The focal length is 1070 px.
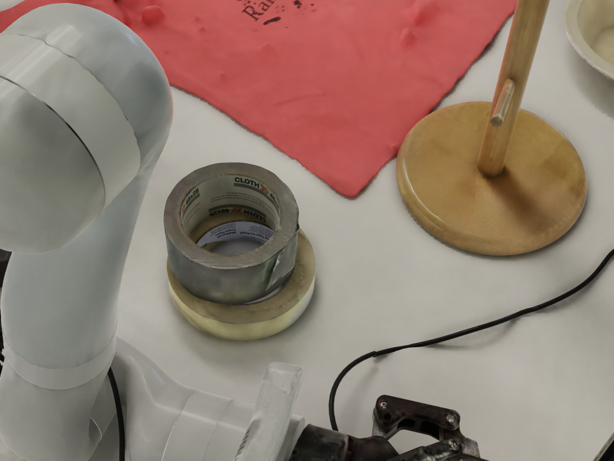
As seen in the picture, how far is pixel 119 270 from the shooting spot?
60.5cm

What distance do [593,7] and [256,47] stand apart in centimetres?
33.0

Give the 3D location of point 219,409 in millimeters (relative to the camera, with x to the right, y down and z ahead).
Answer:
(-59, 121, 721)

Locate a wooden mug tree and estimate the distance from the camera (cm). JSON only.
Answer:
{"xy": [482, 148], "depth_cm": 90.3}

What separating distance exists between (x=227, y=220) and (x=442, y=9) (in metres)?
0.34

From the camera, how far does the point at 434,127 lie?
3.121ft

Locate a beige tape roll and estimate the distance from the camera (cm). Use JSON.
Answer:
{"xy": [301, 292], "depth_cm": 83.1}

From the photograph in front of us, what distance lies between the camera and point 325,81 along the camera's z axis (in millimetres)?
990

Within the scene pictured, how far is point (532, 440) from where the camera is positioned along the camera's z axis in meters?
0.79

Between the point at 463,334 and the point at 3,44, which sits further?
the point at 463,334

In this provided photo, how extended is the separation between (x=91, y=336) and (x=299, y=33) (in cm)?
48.9

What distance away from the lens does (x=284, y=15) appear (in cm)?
104.4

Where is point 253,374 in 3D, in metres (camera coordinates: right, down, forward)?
(-0.040, 0.110, 0.815)

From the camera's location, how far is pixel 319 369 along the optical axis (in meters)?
0.82

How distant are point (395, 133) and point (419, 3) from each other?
6.09 inches

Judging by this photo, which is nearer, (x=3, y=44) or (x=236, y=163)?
(x=3, y=44)

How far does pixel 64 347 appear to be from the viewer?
624 mm

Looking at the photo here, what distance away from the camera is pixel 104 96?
0.47 metres

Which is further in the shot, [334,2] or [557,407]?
[334,2]

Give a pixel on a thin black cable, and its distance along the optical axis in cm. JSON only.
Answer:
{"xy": [536, 308], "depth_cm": 85.4}

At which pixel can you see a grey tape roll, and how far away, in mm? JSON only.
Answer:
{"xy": [211, 188], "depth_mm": 843}
